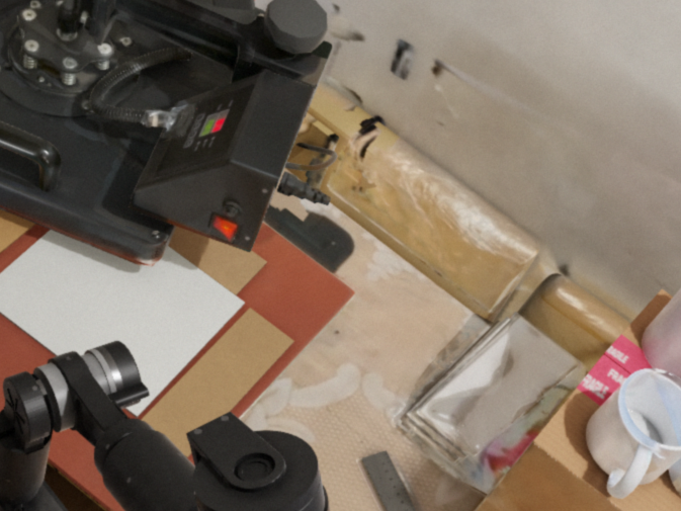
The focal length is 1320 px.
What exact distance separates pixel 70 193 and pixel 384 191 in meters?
0.48

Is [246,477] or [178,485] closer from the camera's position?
[246,477]

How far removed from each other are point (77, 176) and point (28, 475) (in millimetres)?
397

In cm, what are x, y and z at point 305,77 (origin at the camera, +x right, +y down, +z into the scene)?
(-3.7, -18.4, 137.3)

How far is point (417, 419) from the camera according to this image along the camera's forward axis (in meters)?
1.52

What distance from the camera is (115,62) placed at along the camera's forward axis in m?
1.49

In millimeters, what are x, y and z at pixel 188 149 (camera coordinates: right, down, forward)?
(-153, -107, 1335)

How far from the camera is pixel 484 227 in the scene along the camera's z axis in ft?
5.49

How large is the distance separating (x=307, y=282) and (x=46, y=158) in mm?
332

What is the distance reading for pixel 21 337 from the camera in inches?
53.51

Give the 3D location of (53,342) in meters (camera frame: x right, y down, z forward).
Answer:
(-0.298, 0.090, 1.360)

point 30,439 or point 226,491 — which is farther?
point 30,439

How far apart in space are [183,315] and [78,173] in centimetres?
18.8

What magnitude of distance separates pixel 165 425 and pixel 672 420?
0.50 meters

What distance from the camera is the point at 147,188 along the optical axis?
132.9 centimetres

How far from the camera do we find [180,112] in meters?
1.39

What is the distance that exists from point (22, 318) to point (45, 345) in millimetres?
39

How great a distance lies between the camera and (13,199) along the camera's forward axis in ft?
4.53

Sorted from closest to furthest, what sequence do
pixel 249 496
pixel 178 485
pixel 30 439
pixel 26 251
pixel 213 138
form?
pixel 249 496
pixel 178 485
pixel 30 439
pixel 213 138
pixel 26 251

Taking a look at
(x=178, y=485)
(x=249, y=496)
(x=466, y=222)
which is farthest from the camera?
(x=466, y=222)

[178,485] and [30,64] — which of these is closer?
[178,485]

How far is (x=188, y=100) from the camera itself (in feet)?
4.62

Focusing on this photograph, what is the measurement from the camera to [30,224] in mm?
1424
